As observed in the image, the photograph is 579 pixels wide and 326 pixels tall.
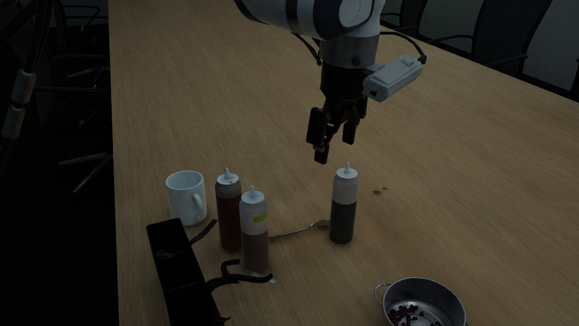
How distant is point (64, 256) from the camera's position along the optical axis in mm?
1929

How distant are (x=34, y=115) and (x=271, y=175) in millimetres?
1508

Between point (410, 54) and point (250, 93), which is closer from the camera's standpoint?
point (250, 93)

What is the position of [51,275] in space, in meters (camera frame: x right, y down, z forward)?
(-0.990, 0.466, 1.830)

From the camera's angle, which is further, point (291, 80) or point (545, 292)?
point (291, 80)

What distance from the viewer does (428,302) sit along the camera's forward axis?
0.712 m

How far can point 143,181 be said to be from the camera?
106.8 cm

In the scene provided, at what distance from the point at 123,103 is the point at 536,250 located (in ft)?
4.265

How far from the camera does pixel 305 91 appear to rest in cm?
161.7

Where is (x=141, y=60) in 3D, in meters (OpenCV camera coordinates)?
(-0.660, -0.457, 1.959)

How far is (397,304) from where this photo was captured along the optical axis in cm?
71.2

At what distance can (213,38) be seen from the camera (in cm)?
231.4

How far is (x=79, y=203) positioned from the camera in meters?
2.256

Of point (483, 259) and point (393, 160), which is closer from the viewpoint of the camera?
point (483, 259)

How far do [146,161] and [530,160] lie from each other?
3.344 feet

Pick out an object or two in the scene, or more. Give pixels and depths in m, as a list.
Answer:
- silver pot (434,297): 0.701 m
- chair (78,116): 2.218 m
- white cup (186,200): 0.880 m
- squeeze bottle (339,213): 0.825 m

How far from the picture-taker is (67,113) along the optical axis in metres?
2.252

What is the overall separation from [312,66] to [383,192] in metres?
1.004
